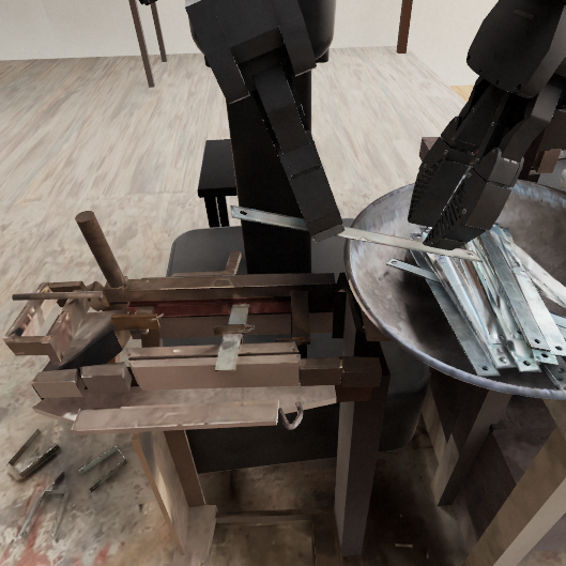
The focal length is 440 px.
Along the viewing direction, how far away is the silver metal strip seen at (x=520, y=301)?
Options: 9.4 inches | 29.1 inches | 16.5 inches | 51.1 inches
16.5 inches
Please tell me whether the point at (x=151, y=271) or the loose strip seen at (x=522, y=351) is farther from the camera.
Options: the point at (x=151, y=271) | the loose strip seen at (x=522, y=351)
the point at (x=151, y=271)
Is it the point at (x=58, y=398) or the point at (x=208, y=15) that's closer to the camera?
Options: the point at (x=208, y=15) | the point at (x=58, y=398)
the point at (x=208, y=15)
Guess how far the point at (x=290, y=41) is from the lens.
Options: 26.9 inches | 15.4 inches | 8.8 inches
8.8 inches
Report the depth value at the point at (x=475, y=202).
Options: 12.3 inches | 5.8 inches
12.3 inches
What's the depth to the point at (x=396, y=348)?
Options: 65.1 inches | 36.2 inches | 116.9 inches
36.2 inches
